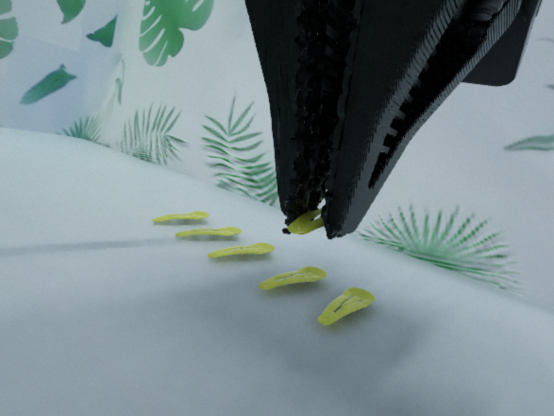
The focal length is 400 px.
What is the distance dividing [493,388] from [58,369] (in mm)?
136

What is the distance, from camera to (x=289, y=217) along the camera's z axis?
0.351 feet

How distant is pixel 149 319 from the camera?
12.8cm

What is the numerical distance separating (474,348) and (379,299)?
4.5cm

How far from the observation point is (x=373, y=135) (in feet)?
0.289

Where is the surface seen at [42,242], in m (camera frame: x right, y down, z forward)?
(-0.102, 0.015, 0.167)

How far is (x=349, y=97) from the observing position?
0.087m

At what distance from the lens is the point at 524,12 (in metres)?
0.134

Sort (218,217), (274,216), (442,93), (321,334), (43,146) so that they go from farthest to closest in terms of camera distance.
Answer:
1. (43,146)
2. (274,216)
3. (218,217)
4. (321,334)
5. (442,93)

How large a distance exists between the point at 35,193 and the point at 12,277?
128 mm

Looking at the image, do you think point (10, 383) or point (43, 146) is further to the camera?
point (43, 146)

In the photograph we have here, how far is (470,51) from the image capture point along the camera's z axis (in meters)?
0.109

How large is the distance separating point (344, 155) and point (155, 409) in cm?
7.3

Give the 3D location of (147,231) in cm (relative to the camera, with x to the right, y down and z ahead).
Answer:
(-7.3, 1.3, 21.8)

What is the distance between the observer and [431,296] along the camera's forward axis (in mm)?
225

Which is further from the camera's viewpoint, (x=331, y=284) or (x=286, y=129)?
(x=331, y=284)

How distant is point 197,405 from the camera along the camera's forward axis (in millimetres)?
95
